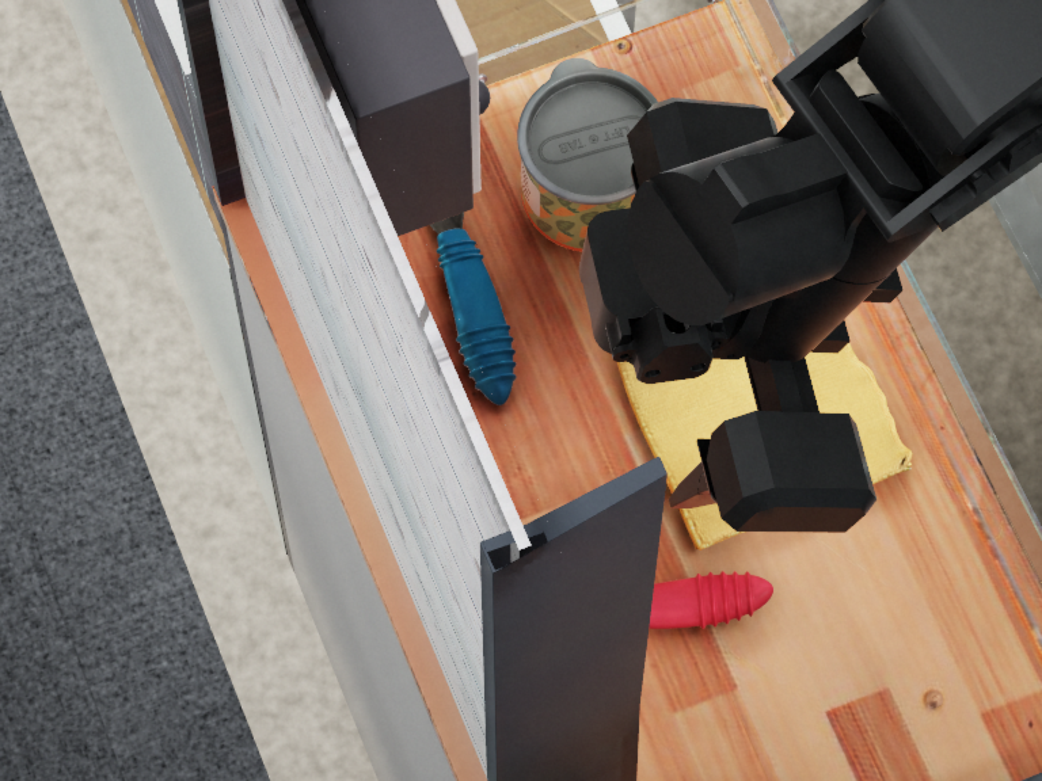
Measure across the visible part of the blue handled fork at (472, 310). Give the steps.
True span ≈ 2.2 cm
Edges: (454, 315), (500, 304)
Span in the image = √((500 - 454)² + (315 - 304)²) = 47 px
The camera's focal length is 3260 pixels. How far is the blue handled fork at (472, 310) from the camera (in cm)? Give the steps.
Distance from the camera = focal length × true span / span in the image = 3260 × 2.2 / 47 = 152.6 cm
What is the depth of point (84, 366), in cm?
203.0
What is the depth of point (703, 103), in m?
1.331
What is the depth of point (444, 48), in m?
1.060
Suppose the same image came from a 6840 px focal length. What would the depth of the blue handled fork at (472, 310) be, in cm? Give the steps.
Distance from the camera = focal length × true span / span in the image = 6840 × 2.2 / 47 = 320.2 cm
